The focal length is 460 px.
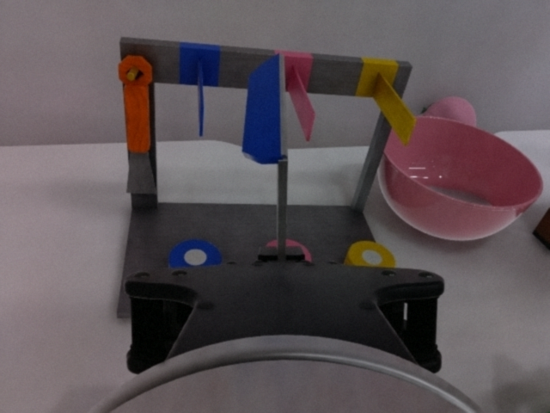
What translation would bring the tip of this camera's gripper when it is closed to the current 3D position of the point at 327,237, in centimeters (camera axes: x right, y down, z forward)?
(4.5, 0.2, 21.1)

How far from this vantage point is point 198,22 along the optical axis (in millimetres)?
436

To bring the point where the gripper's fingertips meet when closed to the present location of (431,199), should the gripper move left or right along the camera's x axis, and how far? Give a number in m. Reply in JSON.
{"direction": "right", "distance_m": 0.127}

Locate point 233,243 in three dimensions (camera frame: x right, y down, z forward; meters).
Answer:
(-0.035, 0.032, 0.386)

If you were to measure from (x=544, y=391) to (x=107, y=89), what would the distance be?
454 millimetres

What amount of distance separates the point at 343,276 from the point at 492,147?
405 millimetres

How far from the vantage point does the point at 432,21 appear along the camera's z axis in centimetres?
50.5

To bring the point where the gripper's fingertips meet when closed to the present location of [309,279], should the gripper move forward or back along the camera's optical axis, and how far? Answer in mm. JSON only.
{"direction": "back", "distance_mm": 74}

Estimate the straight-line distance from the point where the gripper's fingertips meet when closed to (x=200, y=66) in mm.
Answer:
173

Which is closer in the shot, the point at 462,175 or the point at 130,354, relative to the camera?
the point at 130,354

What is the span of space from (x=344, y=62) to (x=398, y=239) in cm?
17.9

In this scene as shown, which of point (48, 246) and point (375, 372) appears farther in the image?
point (48, 246)

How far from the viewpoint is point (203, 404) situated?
34 mm

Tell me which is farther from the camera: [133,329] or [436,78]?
[436,78]

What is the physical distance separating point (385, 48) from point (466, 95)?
0.486ft

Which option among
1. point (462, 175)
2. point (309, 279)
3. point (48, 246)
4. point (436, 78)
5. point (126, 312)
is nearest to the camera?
point (309, 279)

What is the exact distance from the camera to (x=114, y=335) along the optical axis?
314 mm

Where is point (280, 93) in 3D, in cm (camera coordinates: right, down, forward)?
(0.2, -4.2, 16.9)

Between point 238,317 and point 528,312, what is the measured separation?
1.217 ft

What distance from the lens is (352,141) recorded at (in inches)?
23.02

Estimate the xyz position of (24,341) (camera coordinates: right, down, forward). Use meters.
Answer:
(-0.165, 0.089, 0.301)

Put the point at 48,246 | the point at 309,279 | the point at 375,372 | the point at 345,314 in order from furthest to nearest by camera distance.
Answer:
the point at 48,246 → the point at 309,279 → the point at 345,314 → the point at 375,372

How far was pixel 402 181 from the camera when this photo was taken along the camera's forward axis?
0.390 meters

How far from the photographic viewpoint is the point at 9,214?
387mm

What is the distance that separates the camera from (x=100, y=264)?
360 mm

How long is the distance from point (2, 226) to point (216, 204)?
0.178 m

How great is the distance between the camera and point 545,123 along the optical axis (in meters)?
0.664
